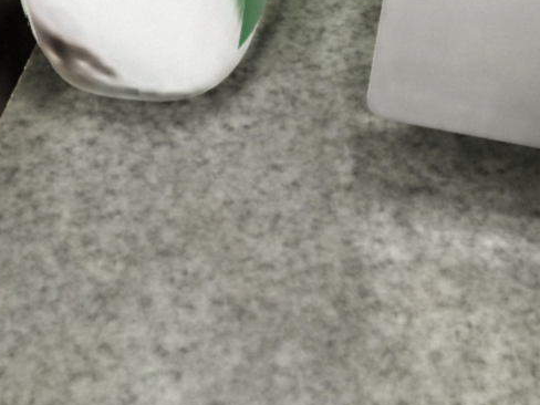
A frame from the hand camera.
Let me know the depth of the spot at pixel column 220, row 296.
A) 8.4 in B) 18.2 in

A

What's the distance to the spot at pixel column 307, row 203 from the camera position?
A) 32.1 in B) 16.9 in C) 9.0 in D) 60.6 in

C

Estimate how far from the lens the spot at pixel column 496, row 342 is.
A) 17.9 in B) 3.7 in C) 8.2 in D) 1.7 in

C

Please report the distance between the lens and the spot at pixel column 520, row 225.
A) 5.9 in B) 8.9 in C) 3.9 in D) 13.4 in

B

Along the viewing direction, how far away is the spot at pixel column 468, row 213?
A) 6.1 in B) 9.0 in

B

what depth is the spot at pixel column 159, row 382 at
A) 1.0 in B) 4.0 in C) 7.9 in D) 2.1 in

C

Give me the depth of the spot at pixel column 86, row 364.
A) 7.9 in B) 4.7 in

A

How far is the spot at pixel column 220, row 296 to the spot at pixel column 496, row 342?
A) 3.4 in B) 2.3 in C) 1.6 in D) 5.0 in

B

